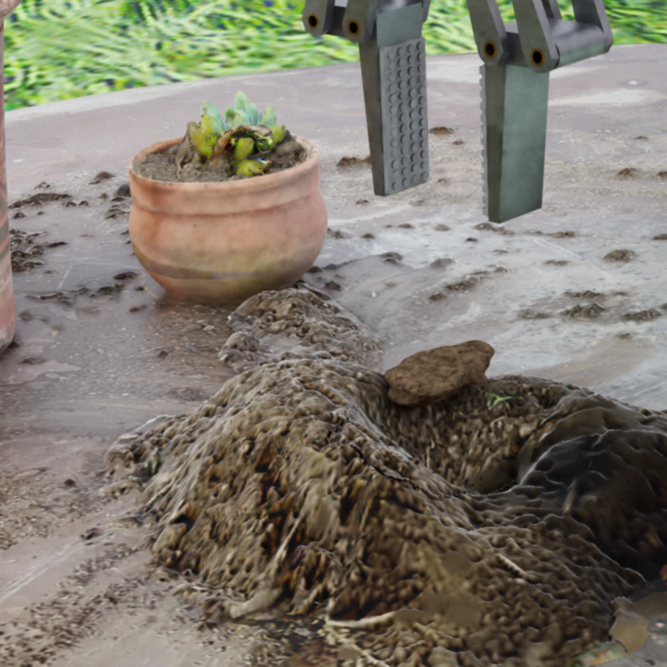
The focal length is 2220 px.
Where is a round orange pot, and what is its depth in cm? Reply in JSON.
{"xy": [217, 204], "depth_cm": 98.6}
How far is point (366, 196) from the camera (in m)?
1.177
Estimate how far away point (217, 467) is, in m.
0.773
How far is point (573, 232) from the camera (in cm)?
109.1
